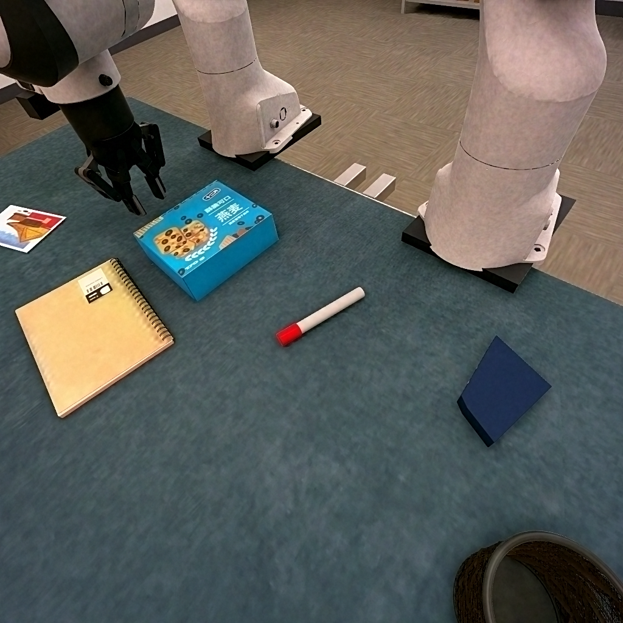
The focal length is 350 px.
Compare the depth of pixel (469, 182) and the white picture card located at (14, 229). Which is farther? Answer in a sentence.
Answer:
The white picture card located at (14, 229) lies farther out.
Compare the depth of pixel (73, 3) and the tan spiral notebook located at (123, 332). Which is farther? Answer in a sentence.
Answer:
The tan spiral notebook located at (123, 332) lies farther out.
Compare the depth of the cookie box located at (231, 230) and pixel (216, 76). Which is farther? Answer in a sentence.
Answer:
Pixel (216, 76) lies farther out.
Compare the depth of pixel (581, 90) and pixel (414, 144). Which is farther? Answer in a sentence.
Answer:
Pixel (414, 144) lies farther out.
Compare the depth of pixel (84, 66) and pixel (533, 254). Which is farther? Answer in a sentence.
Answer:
Pixel (533, 254) lies farther out.
